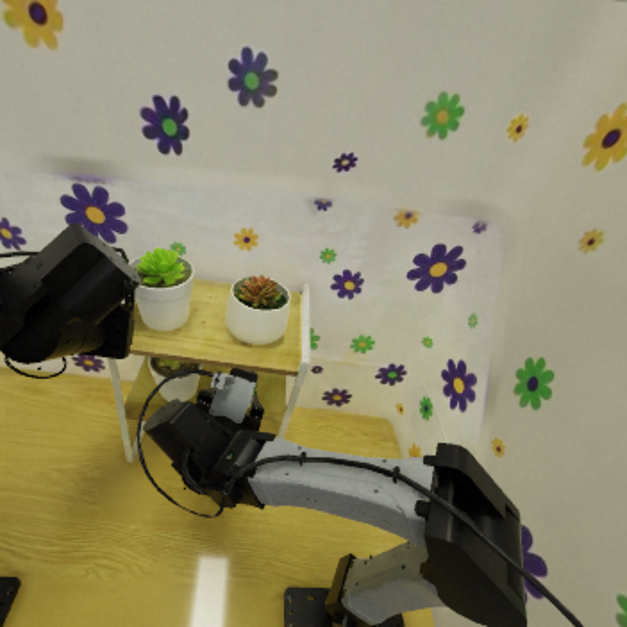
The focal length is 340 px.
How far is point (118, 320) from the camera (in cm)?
40.4
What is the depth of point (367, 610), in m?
0.433
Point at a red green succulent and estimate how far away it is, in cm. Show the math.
Position in the image: (250, 295)
Opposite edges: (251, 342), (264, 277)
Apparent span = sqrt((264 - 251)^2 + (342 - 277)^2) = 66 px
Physical span: about 10.3 cm
Distance = focal length * physical span / apparent span = 340 * 10.3 / 66 = 53.1 cm
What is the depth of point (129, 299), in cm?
31.4
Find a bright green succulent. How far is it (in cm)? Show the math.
Position in the image: (170, 295)
Opposite edges: (158, 246), (173, 329)
Apparent span = sqrt((173 - 158)^2 + (329 - 246)^2) = 84 px
Physical span: about 12.1 cm
Distance = focal length * physical span / apparent span = 340 * 12.1 / 84 = 49.0 cm
